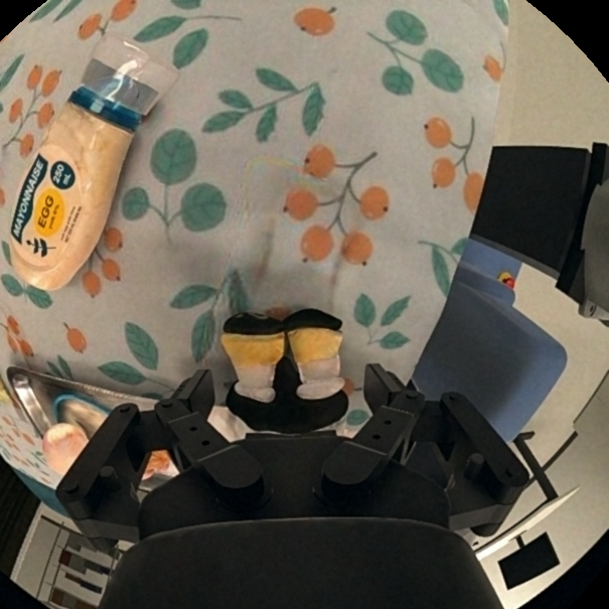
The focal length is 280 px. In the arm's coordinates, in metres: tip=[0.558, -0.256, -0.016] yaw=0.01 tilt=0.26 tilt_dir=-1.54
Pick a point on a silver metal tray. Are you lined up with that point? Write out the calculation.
Silver metal tray: pixel (27, 393)
Spot straight below the gripper: (287, 361)
Offset right in the picture ≈ -0.314 m
Offset up in the picture ≈ -0.068 m
Picture right, in the arm's axes = (cos(yaw), sin(yaw)) = (cos(0.01), sin(0.01)) = (1.000, 0.010)
Picture up, in the arm's axes = (-sin(yaw), cos(yaw)) = (-0.010, 1.000)
Move = offset right × picture right + offset up × picture up = -0.314 × (1.000, 0.010) + (-0.068) × (-0.010, 1.000) = (-0.313, -0.071) m
Target = tip + move = (0.558, -0.256) + (-0.313, -0.071) = (0.245, -0.327) m
Distance to move = √((-0.313)² + (-0.071)²) = 0.321 m
Lined up (within 0.02 m)? 0.321 ≥ 0.02, so no
